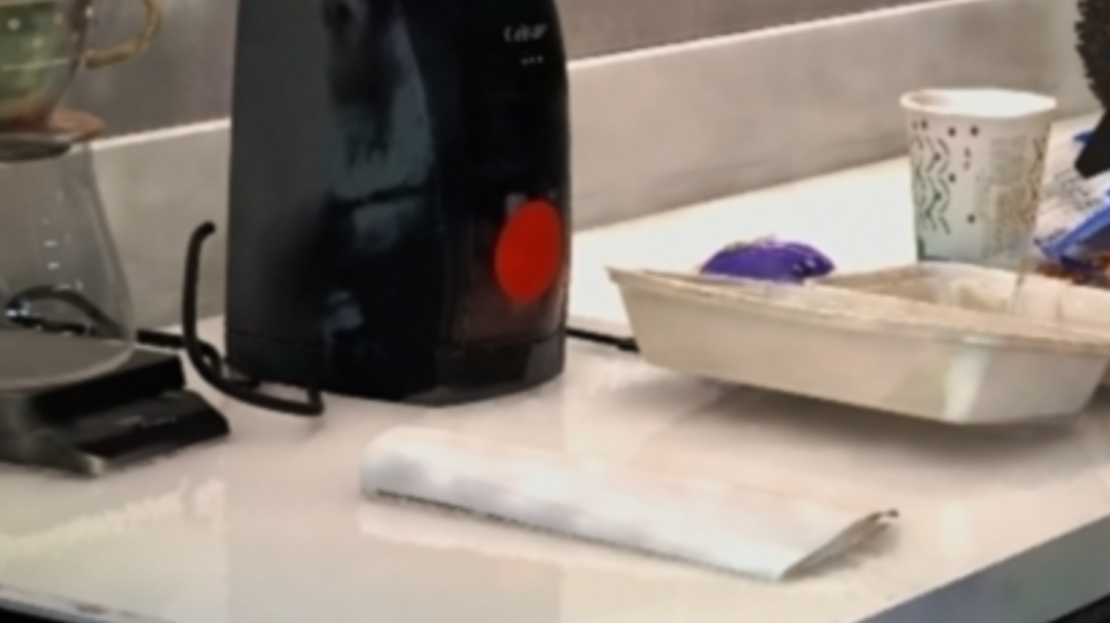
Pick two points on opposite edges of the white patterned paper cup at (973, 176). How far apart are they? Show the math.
Physical size ≈ 7.4 cm
Opposite edges: (911, 168), (1041, 186)
Size in pixels = √((1041 − 911)² + (186 − 168)²) = 131 px
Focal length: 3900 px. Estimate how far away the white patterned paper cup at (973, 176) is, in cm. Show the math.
Depth = focal length × physical size / size in pixels = 3900 × 7.4 / 131 = 220.3 cm
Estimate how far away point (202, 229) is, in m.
1.939
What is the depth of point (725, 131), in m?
2.531
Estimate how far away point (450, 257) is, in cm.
189.6
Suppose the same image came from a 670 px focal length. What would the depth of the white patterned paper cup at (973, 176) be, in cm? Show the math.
Depth = focal length × physical size / size in pixels = 670 × 7.4 / 131 = 37.8 cm
